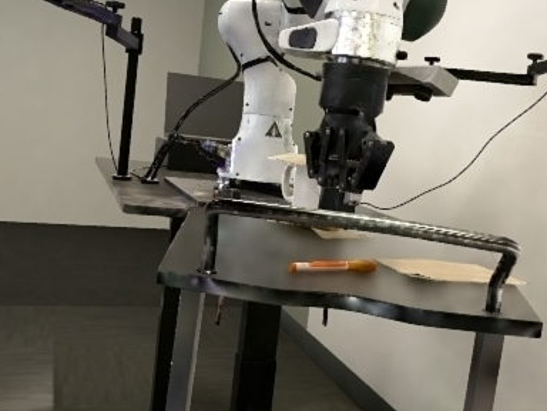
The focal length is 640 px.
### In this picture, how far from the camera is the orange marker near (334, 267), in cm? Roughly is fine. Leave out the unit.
73

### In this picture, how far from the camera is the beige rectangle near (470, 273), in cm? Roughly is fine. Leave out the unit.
82

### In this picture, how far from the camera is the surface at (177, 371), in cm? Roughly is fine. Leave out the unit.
70

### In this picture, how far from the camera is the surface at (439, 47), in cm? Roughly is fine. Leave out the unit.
234

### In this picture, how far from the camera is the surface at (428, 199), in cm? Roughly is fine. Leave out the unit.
236

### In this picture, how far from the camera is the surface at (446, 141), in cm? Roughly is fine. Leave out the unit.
227

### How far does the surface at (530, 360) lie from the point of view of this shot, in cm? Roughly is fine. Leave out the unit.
184

